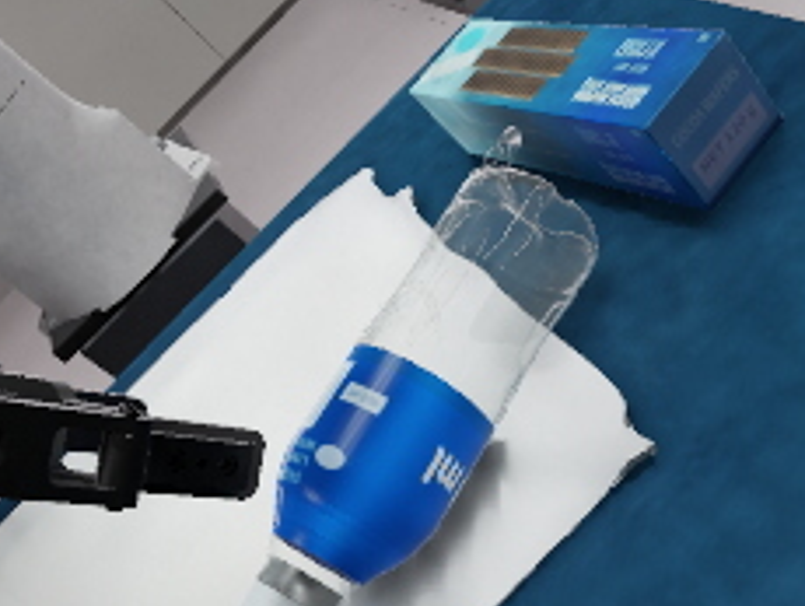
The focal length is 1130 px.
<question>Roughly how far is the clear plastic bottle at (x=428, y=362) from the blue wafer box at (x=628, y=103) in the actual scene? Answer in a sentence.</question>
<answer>It comes to 131 mm.</answer>
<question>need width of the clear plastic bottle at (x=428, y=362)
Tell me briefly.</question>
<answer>About 62 mm, judging by the image.</answer>
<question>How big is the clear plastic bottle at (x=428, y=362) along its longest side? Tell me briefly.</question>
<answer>About 180 mm.</answer>
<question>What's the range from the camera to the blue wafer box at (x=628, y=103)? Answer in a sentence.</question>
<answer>Its depth is about 445 mm.</answer>
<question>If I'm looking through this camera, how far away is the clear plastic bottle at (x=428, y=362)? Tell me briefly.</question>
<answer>About 410 mm from the camera.</answer>
